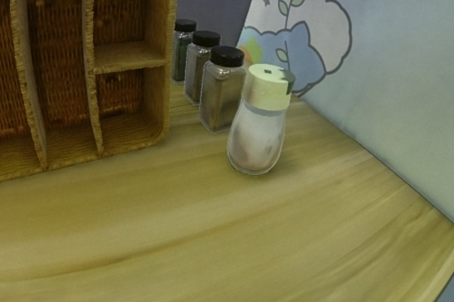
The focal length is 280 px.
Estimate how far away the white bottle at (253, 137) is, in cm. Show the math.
True size ~ 5.7 cm
Edge pixels: (229, 132), (282, 144)
Size in the image = sqrt((282 - 229)**2 + (144 - 132)**2) = 54 px
Depth = focal length * true size / size in the image = 280 * 5.7 / 54 = 29.6 cm
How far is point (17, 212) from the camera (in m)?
0.19
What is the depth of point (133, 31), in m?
0.30
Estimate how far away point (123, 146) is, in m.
0.30
